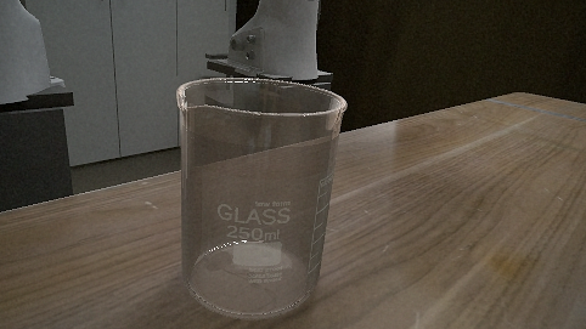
The translucent beaker at pixel [241, 267] or the spot at [393, 188], farther from camera?
The spot at [393, 188].
Pick the nearer of the spot at [114, 234] and the spot at [544, 117].
The spot at [114, 234].
Camera-to-spot at [281, 73] range?
About 72.8 centimetres.
